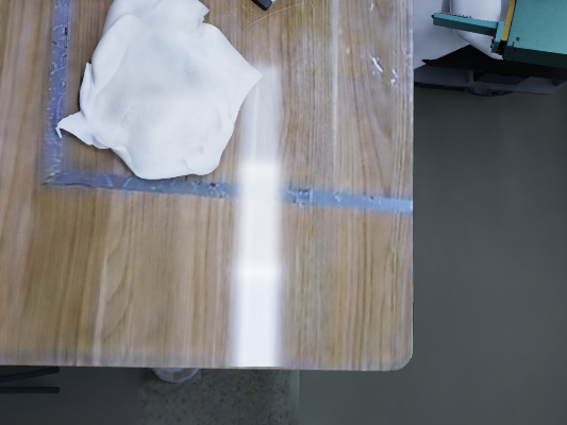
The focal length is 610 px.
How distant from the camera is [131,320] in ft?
2.359

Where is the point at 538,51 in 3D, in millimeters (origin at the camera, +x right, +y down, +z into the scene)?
(295, -186, 702)

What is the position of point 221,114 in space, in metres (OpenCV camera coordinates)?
(-0.078, -0.125, 0.768)

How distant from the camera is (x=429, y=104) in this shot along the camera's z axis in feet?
5.913

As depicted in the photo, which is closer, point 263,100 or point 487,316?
point 263,100

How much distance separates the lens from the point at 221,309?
742mm

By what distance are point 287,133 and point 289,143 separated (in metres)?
0.014

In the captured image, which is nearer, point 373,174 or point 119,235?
point 119,235

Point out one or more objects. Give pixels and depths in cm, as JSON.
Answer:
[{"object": "white cloth", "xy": [178, 108], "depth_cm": 75.3}]

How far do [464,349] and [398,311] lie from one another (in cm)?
103.6

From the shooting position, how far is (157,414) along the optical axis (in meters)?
1.532

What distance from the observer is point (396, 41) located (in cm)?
83.9

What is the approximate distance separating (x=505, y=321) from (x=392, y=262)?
1116 mm

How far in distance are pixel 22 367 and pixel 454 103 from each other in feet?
4.580

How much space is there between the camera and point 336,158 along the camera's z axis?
79.8cm

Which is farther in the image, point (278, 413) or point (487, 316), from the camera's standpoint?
point (487, 316)

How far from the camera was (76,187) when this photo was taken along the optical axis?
727 mm

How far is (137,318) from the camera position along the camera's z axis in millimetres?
721
